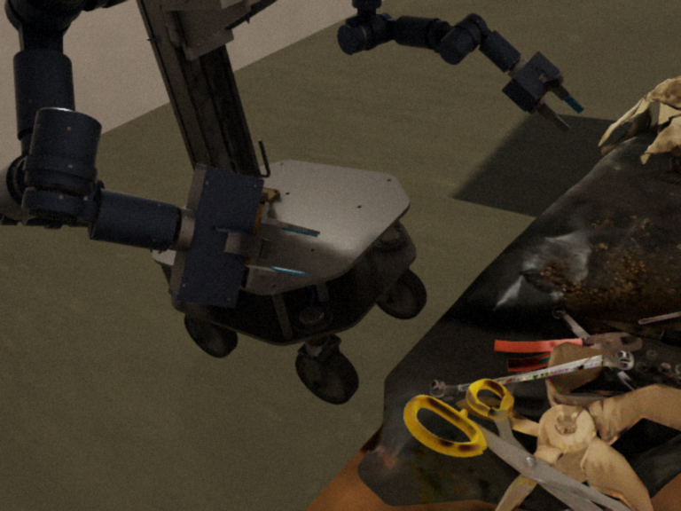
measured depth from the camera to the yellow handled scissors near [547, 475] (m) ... 0.62
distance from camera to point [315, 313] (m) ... 1.43
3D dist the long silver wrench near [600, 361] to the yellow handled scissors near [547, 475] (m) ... 0.15
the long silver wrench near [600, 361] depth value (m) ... 0.69
